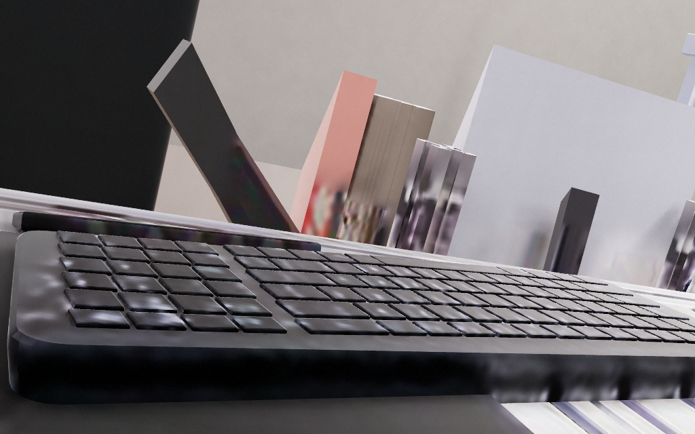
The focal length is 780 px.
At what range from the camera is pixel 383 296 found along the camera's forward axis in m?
0.303

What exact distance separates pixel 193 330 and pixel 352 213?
0.508 m

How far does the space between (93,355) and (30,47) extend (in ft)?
1.757

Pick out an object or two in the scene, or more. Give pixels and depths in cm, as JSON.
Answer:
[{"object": "black keyboard", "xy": [73, 308], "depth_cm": 21.3}]

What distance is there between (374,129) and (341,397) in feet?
1.605

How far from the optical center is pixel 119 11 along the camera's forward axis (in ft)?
2.215

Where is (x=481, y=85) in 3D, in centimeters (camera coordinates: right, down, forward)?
(12.1, -11.9, 70.3)

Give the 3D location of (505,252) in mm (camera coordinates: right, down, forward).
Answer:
(155, 35, 762)

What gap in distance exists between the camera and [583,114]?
75.0 cm

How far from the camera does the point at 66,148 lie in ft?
2.266

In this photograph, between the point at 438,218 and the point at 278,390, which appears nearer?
the point at 278,390

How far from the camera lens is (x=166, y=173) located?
3.836ft

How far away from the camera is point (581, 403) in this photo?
29.8 centimetres

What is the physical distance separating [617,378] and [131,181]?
527mm

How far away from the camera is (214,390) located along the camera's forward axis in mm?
215

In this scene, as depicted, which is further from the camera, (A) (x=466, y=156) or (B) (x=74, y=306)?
(A) (x=466, y=156)

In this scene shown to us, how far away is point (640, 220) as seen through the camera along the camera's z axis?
2.687 feet

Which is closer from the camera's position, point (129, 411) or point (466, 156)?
point (129, 411)
